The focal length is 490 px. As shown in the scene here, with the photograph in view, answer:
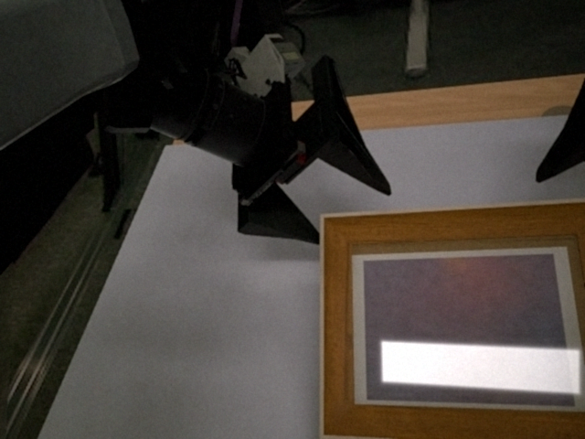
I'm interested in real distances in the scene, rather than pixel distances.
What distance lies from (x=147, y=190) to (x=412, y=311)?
1.340ft

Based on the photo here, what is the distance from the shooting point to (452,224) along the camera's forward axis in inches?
17.22

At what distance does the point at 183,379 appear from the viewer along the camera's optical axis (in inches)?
19.27

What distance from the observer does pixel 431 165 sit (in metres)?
0.586

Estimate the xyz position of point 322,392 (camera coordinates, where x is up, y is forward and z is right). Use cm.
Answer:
(-14.6, 41.7, 2.5)

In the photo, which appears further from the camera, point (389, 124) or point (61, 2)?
point (389, 124)

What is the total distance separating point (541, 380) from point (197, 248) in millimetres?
380

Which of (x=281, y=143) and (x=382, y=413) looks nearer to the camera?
(x=281, y=143)

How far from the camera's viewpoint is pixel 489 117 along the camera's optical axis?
2.085ft

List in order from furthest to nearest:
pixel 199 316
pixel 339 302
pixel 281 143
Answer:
pixel 199 316
pixel 339 302
pixel 281 143

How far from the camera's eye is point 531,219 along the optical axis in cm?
42.1

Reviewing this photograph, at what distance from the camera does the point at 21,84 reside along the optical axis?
0.206 meters

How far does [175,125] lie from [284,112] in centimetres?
8.5

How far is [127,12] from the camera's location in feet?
0.881

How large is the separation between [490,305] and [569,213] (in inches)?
3.99

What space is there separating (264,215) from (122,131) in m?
0.147

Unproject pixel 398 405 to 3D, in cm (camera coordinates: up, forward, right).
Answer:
(-15.4, 40.9, 8.8)

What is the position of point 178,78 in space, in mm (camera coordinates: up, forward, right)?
(99, 346, -80)

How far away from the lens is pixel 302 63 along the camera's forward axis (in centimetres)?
45.6

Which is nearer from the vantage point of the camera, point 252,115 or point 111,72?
point 111,72

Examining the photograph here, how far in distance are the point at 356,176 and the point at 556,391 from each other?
0.228 meters

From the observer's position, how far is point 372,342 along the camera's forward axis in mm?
431

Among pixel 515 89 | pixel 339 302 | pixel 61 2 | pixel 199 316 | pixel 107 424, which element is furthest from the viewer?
pixel 515 89
